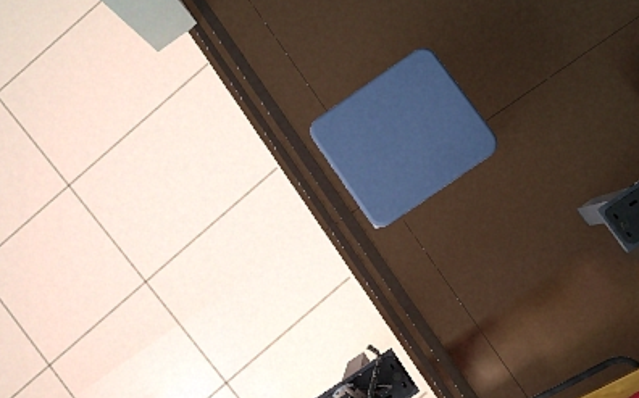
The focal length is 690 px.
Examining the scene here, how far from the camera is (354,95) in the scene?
1.40 m

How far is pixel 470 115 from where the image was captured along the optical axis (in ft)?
4.51

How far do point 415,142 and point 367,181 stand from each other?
0.12m

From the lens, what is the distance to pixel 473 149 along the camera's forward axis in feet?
4.49

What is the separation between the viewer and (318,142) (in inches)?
55.05

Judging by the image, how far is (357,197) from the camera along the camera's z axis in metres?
1.38

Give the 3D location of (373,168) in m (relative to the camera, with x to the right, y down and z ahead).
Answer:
(0.109, -0.062, 1.383)

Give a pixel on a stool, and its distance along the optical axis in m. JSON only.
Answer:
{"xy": [397, 113], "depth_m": 1.387}

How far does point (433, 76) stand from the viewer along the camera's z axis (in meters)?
1.39

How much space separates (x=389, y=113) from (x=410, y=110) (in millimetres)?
42

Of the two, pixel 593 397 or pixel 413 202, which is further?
pixel 413 202

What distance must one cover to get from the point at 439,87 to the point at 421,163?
0.16 metres

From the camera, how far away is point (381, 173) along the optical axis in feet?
4.53

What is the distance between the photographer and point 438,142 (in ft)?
4.51

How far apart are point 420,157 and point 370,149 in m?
0.10

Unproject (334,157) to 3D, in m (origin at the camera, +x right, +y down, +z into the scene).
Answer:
(0.032, -0.085, 1.392)
